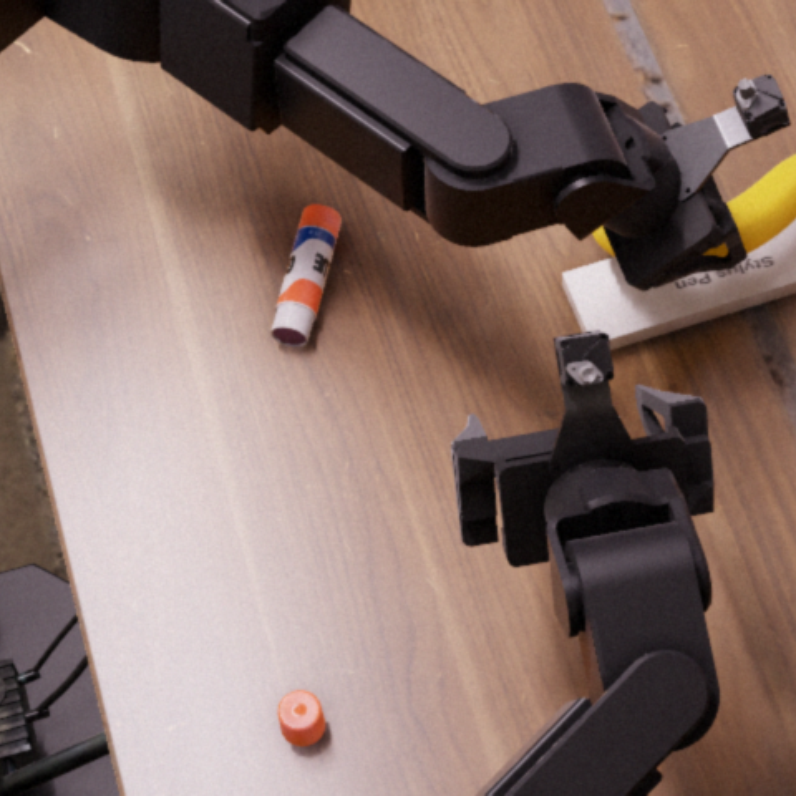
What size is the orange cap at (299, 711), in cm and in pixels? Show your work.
Real size ≈ 3.5 cm
Opposite edges: (295, 689), (307, 745)
Size in the image = √((307 − 295)² + (745 − 689)²) = 57 px
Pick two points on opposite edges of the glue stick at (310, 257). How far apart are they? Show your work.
Real size ≈ 9.9 cm
Opposite edges: (287, 344), (325, 205)
Size in the image = √((325 − 287)² + (344 − 205)²) = 144 px
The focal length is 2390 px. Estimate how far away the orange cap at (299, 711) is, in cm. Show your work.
Depth = focal length × real size / size in the image = 2390 × 3.5 / 57 = 146.8 cm
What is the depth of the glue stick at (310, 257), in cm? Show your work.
Depth = focal length × real size / size in the image = 2390 × 9.9 / 144 = 164.3 cm
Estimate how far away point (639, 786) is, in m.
1.18
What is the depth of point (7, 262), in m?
1.61
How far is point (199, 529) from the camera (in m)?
1.50
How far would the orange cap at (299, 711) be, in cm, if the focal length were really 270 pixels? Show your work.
Depth = focal length × real size / size in the image = 270 × 3.5 / 57 = 16.6 cm
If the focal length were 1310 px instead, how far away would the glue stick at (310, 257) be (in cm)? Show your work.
Depth = focal length × real size / size in the image = 1310 × 9.9 / 144 = 90.1 cm
